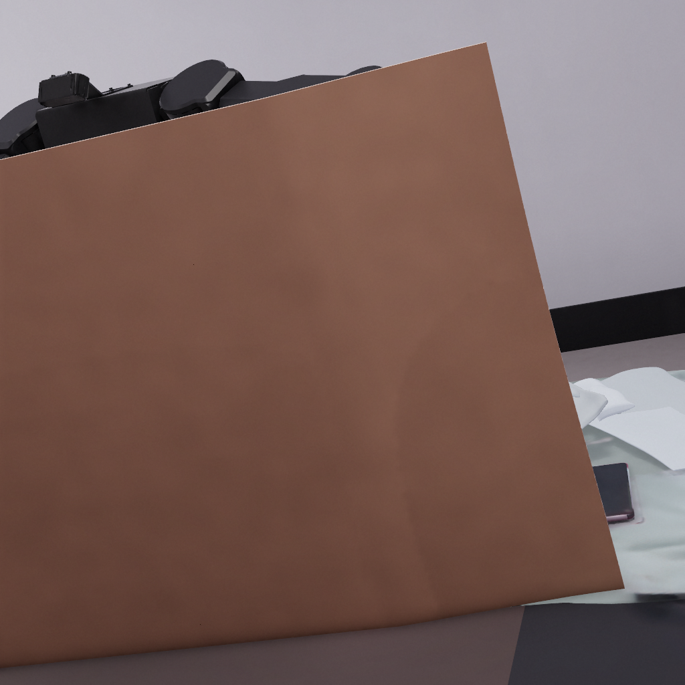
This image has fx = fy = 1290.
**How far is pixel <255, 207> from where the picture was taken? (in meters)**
roughly 1.30 m

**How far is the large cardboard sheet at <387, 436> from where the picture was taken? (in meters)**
roughly 1.37 m

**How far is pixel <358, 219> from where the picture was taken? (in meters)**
roughly 1.30 m

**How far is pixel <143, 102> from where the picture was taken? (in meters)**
roughly 2.04 m

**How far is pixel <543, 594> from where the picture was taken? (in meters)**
roughly 1.41 m

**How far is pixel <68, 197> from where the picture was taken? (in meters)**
roughly 1.34 m

